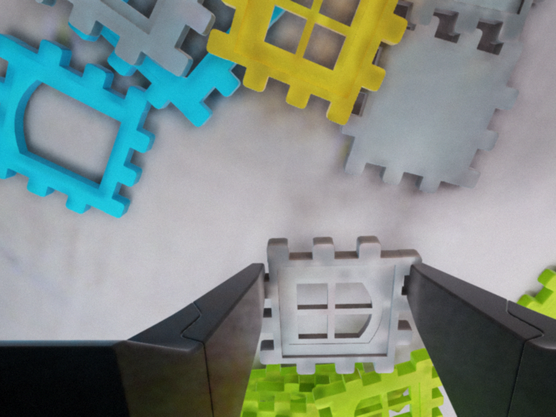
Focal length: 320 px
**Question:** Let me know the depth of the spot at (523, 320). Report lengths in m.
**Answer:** 0.061 metres.

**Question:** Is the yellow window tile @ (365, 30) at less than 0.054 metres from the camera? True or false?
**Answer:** False.

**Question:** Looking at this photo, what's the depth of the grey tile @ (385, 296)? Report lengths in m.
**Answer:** 0.106 metres.

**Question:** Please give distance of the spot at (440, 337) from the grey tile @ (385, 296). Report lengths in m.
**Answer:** 0.025 metres.

